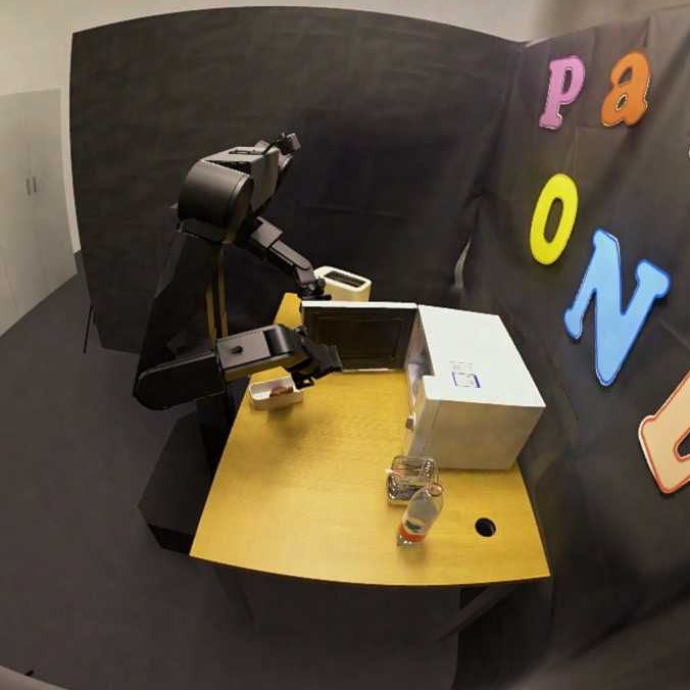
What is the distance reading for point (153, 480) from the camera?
132.9cm

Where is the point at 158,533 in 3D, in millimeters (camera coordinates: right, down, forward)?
(-693, 701, 1206)

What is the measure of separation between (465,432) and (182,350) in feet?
2.137

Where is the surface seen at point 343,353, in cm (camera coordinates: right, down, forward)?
(-0.5, 2.7, 121.1)

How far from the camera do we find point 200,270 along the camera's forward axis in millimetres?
641

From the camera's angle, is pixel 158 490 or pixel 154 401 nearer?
pixel 154 401

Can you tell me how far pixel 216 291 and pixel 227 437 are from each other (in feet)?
1.684

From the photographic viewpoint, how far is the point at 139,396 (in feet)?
2.109

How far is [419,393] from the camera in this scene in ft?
2.920

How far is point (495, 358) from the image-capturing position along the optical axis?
0.959m

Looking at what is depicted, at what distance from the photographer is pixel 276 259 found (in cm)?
128.1

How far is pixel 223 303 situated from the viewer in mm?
1062

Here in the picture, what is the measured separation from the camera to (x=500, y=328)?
110.3 cm

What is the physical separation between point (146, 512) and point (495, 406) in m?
1.235

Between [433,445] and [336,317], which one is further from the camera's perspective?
[336,317]

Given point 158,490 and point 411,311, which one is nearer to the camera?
point 411,311

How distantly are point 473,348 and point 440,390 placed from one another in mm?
221
